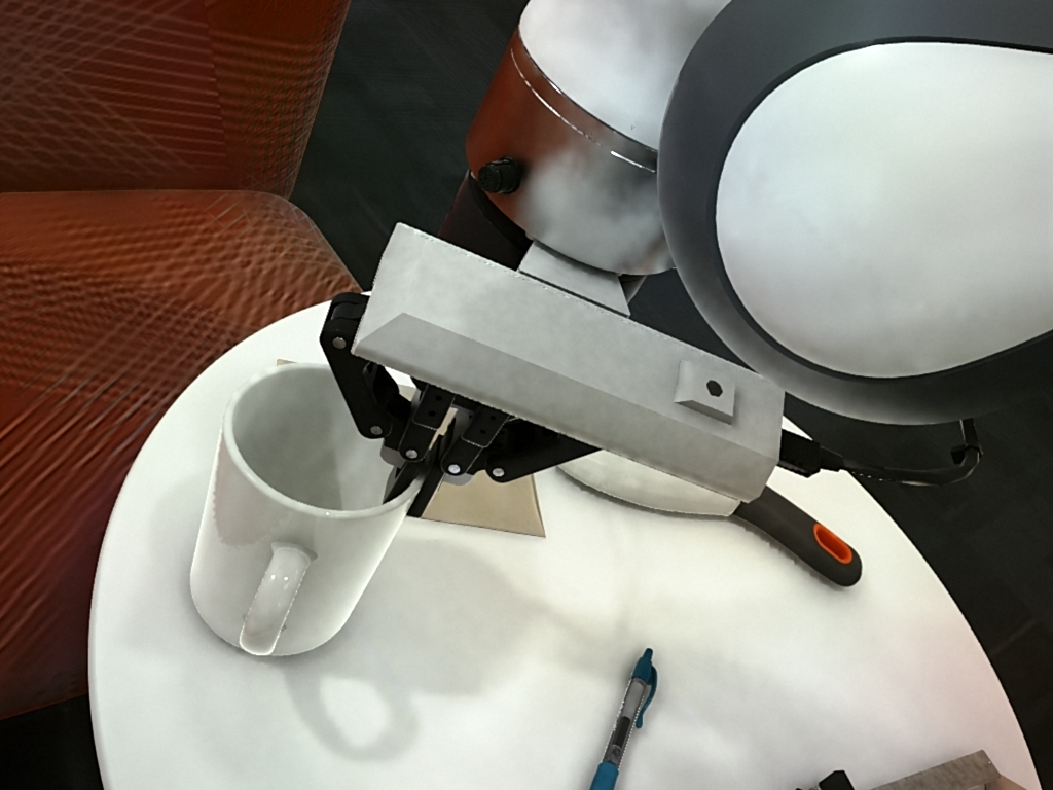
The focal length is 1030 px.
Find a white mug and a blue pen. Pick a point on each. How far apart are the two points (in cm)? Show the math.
White mug: at (289, 543), depth ≈ 43.3 cm
Blue pen: at (640, 671), depth ≈ 58.7 cm
Offset across the image ≈ 19.0 cm
Depth offset = 58.7 - 43.3 = 15.4 cm
Straight-line distance = √(offset across the image² + depth offset²) = √(19.0² + 15.4²) = 24.5 cm
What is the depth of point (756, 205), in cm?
19.8
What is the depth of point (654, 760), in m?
0.562
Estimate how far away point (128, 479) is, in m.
0.540
